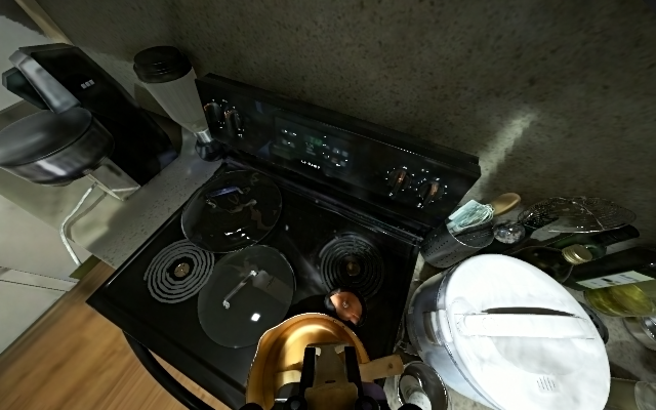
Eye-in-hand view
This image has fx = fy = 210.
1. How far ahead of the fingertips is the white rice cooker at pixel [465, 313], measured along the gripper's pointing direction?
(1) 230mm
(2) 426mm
1
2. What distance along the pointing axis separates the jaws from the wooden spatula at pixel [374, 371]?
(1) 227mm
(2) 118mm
1
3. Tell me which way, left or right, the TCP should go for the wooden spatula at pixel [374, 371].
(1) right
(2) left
1
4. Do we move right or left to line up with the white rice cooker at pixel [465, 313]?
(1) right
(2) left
1
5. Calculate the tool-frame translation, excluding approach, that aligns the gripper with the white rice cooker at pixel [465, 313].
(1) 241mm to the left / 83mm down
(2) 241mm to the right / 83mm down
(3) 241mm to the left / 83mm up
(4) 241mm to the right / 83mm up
2
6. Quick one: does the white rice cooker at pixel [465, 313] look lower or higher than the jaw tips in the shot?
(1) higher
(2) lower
1
